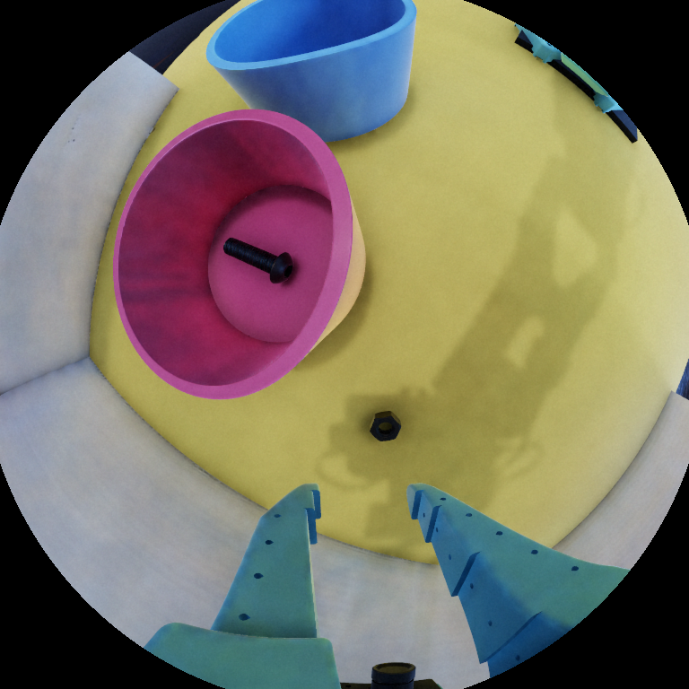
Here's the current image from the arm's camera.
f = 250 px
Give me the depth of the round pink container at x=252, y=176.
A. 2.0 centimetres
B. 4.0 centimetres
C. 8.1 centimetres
C
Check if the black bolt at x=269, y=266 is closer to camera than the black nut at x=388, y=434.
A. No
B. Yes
B
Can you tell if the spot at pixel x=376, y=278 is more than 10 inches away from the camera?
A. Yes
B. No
B
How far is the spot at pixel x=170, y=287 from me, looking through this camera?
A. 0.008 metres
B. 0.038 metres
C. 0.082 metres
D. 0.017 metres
C
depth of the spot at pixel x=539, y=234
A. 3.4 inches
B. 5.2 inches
A
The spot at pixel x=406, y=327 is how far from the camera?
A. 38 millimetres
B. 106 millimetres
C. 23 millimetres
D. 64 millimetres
B
